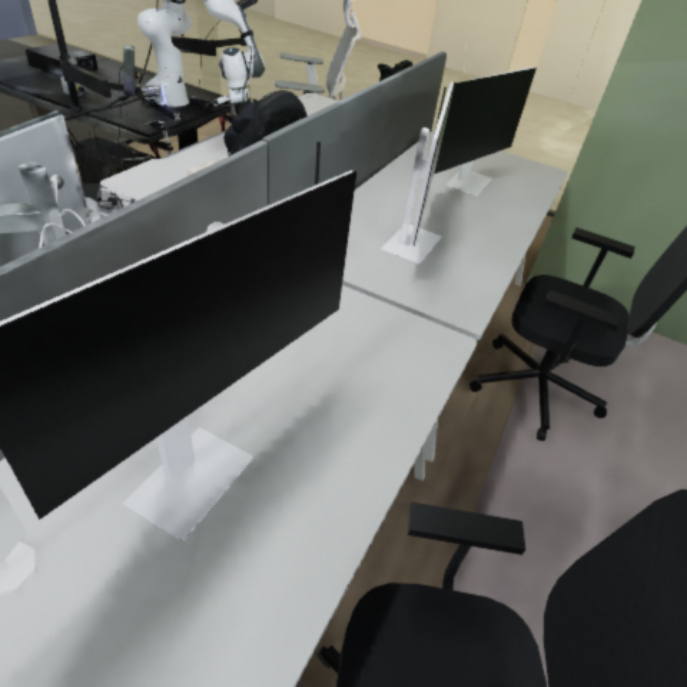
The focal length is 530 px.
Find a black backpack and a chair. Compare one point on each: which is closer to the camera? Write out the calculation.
Black backpack: pixel (255, 128), depth ≈ 161.6 cm
Chair: pixel (351, 33), depth ≈ 357.8 cm
Comparison: 161.6 < 357.8
Answer: black backpack
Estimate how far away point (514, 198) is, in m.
2.442
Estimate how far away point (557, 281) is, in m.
2.411
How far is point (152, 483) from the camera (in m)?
1.136
